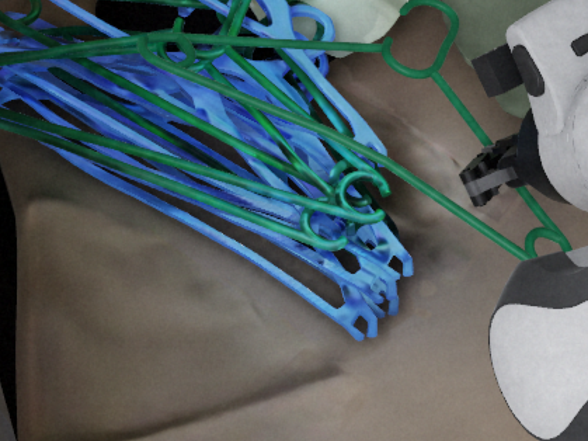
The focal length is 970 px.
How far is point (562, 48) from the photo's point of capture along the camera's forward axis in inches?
20.89

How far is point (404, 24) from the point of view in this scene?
920mm

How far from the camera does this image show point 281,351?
2.403 ft

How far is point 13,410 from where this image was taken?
0.815 meters

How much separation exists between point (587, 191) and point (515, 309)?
0.370ft

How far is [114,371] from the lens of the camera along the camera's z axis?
0.724 metres

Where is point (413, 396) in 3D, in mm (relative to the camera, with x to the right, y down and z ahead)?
(88, 130, 716)

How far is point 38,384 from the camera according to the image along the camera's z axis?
72.4 cm

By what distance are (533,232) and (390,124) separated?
19.5 cm

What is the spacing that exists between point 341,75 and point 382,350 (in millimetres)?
277

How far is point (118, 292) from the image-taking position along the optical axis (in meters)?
0.753

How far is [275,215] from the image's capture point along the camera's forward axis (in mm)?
769

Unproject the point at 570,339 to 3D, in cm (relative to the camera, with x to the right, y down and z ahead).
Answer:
(11.6, 5.0, 40.8)

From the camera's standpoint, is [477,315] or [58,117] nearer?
[477,315]

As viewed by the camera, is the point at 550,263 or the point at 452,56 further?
the point at 452,56

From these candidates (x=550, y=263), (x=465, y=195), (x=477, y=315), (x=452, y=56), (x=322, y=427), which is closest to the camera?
(x=550, y=263)
